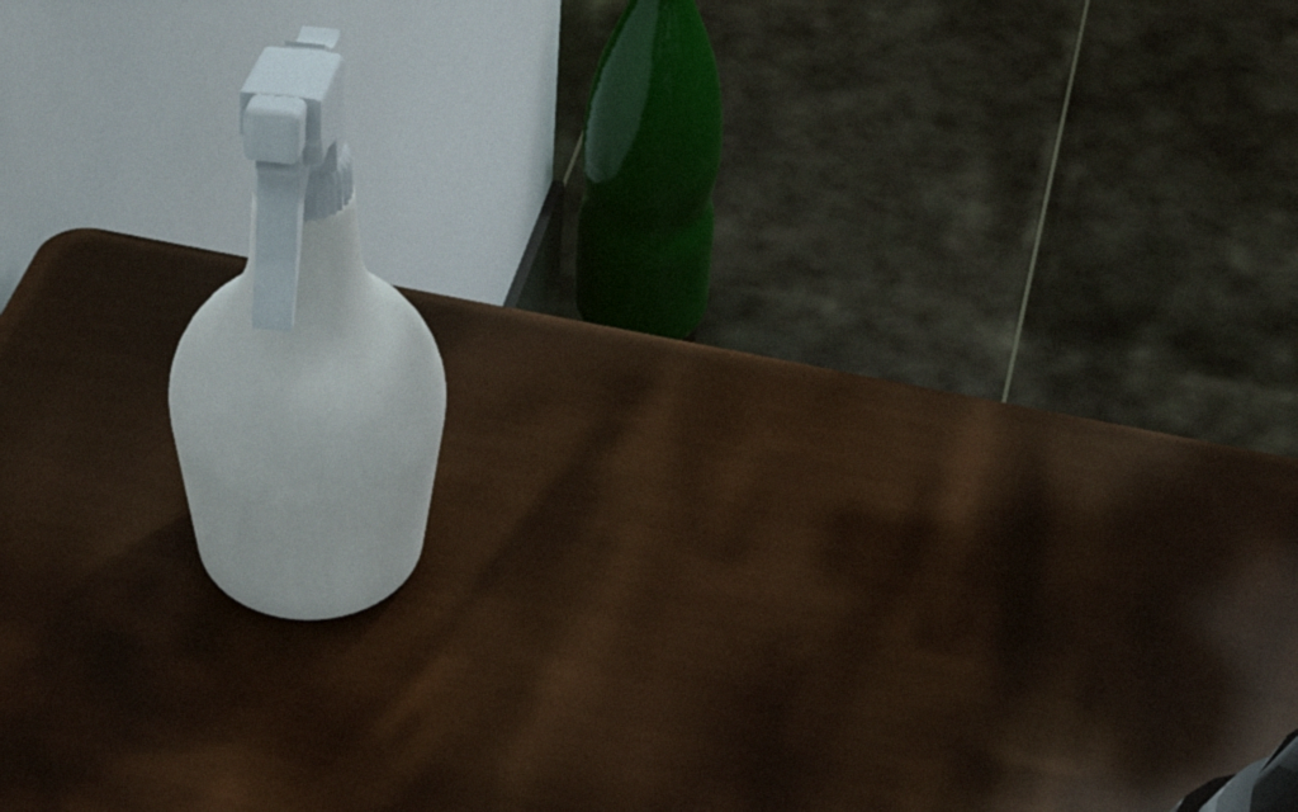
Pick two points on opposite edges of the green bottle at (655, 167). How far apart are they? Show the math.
Real size ≈ 9.9 cm
Opposite edges: (581, 160), (718, 173)
Size in pixels = √((718 − 581)² + (173 − 160)²) = 138 px
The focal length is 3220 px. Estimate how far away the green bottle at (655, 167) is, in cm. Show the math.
Depth = focal length × real size ÷ size in pixels = 3220 × 9.9 ÷ 138 = 231.0 cm
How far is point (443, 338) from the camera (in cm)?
118.4
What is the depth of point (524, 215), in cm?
228.3
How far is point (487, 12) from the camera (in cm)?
201.1
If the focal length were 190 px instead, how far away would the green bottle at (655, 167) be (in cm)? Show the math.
Depth = focal length × real size ÷ size in pixels = 190 × 9.9 ÷ 138 = 13.6 cm
